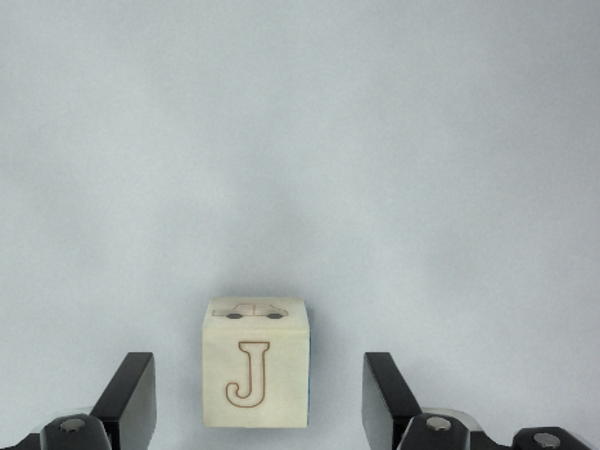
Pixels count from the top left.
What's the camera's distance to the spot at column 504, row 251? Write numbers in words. twenty centimetres
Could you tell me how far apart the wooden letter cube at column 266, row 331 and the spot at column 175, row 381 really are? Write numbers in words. five centimetres
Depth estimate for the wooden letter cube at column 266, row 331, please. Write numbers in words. sixteen centimetres
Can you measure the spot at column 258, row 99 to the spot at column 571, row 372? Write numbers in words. thirteen centimetres
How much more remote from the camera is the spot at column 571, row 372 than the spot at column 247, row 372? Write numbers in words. four centimetres
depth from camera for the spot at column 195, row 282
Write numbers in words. nineteen centimetres
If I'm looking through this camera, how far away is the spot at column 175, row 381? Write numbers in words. twenty centimetres
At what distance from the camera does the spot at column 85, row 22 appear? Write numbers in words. eighteen centimetres
